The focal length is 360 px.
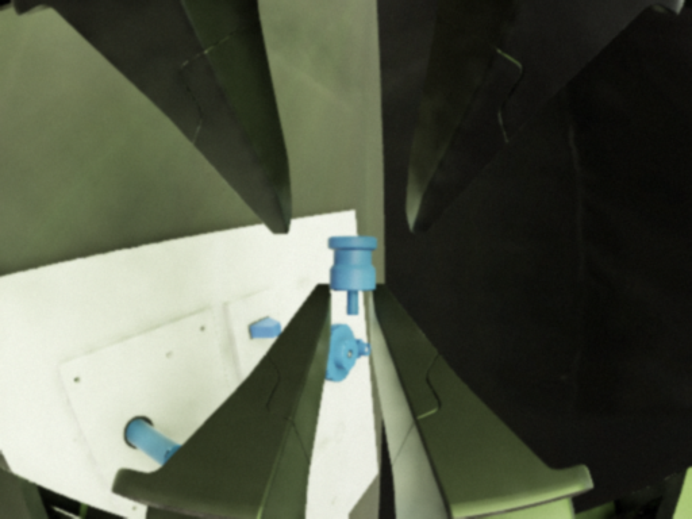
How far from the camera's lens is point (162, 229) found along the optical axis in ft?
0.679

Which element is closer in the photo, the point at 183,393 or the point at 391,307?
the point at 391,307

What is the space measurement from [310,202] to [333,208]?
43mm

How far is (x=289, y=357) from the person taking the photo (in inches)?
2.97

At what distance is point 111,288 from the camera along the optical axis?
17.0cm

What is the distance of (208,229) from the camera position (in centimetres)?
24.1

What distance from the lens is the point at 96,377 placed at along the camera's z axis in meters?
0.150

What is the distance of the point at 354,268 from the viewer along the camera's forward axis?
0.321 ft

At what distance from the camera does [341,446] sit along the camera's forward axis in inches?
15.08

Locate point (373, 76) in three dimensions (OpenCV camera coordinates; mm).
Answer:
(41, -271, 485)

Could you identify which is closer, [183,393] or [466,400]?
[466,400]

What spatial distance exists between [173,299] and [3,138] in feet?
0.462

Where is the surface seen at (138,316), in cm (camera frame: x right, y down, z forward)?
(-12.1, 3.4, 18.5)

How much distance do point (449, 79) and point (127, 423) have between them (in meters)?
0.217

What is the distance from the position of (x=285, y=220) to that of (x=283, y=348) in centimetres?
3.0

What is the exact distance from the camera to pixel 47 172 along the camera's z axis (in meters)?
0.139

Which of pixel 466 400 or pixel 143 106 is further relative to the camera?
pixel 143 106
